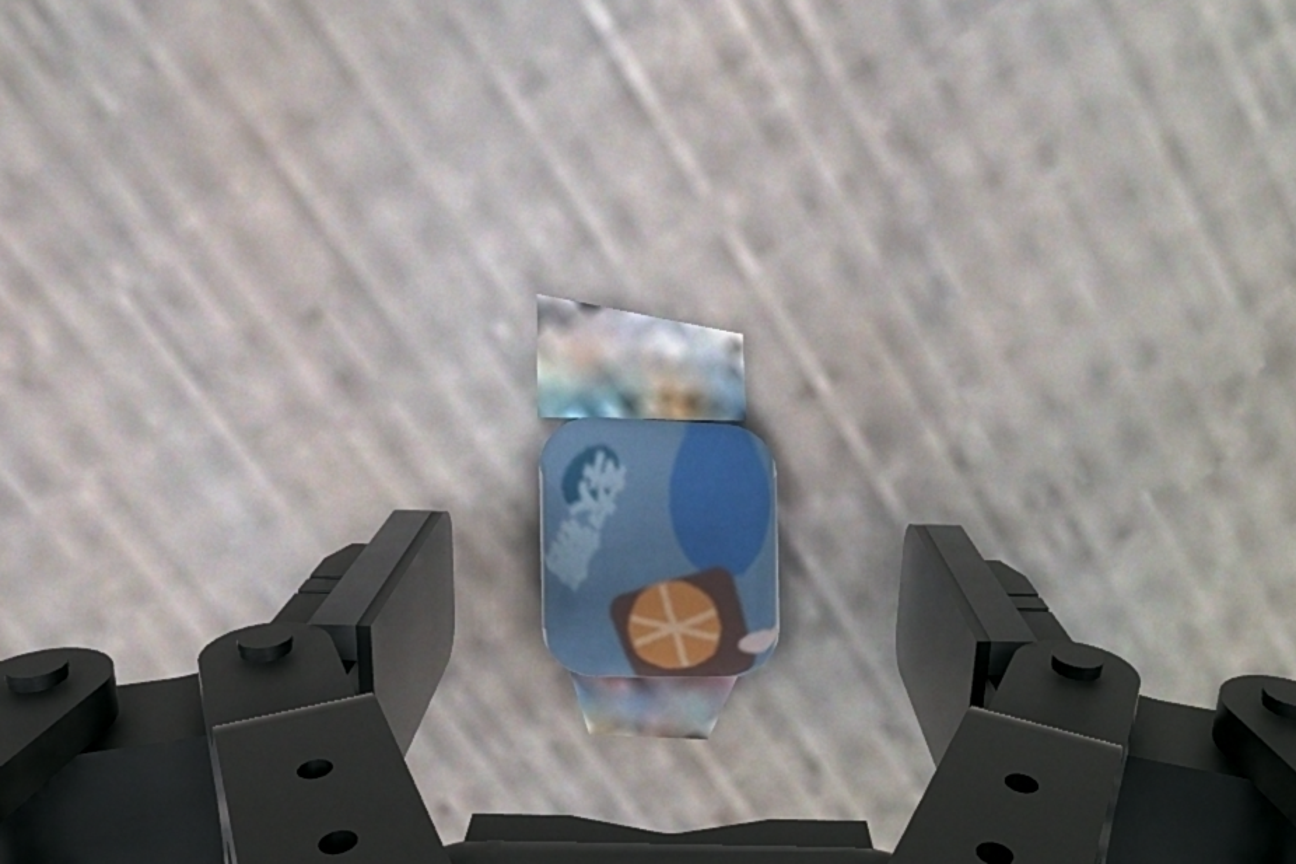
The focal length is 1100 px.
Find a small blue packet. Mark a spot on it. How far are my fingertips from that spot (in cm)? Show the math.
Where the fingertips would meet: pixel (678, 585), depth ≈ 15.1 cm
Small blue packet: pixel (658, 658), depth ≈ 16.7 cm
Ahead = object depth − fingertip depth = 16.7 − 15.1 = 1.6 cm
Right of the fingertips ≈ -0.4 cm
Down from the fingertips ≈ 1.3 cm
Distance = √(ahead² + right² + down²) = √(1.6² + (-0.4)² + 1.3²) = 2.1 cm
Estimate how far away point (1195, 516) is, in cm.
17.1
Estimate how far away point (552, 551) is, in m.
0.163
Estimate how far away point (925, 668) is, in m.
0.137
